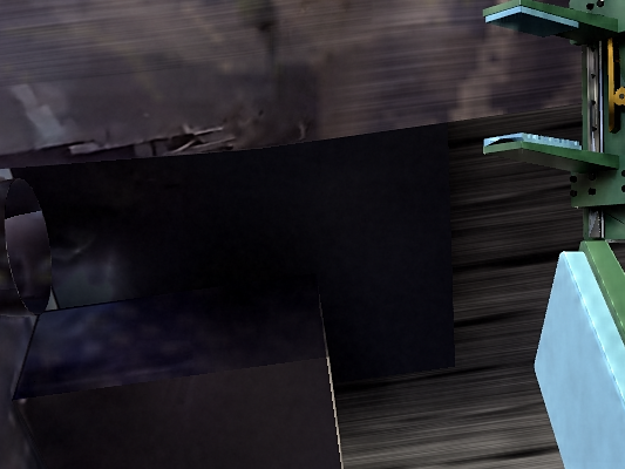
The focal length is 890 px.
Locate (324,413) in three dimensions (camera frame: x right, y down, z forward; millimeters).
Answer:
(21, 324, 1613)

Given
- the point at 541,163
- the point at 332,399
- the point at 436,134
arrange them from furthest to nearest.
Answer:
the point at 436,134
the point at 332,399
the point at 541,163

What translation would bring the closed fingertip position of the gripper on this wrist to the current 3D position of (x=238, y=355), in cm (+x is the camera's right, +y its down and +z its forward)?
(-11.9, 20.0, 141.6)

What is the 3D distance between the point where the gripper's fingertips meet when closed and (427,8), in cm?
65.9

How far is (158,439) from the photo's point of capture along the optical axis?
161.7 cm

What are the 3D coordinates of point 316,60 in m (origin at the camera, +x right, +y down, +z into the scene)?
(0.003, -0.153, 0.780)

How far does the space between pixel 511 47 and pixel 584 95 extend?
0.289 metres

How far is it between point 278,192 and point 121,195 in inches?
12.12

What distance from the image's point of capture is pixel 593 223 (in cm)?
50.0

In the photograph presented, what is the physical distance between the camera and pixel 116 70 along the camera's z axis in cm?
76.7

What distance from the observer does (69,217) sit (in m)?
1.748

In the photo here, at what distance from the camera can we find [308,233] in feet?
5.961

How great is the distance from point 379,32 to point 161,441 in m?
1.075

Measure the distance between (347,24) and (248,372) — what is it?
0.884 metres

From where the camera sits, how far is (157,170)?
1.707 m

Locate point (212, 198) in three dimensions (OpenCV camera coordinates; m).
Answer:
(-0.197, -0.071, 1.752)

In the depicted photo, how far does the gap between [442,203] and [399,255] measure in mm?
147

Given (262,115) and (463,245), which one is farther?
(463,245)

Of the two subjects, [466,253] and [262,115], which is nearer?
[262,115]

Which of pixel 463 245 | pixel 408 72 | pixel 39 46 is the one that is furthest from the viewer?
pixel 463 245

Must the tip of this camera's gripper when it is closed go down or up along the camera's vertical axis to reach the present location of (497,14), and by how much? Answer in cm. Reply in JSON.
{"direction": "up", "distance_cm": 12.1}

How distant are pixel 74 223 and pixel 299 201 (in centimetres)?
45.0

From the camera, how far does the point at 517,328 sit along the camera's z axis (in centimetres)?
201.2

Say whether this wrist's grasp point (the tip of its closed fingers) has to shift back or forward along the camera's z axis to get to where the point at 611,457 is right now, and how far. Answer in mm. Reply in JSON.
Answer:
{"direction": "back", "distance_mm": 25}

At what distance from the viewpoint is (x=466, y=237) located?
6.108ft

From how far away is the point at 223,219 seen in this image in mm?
1781

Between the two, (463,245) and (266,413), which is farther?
(463,245)
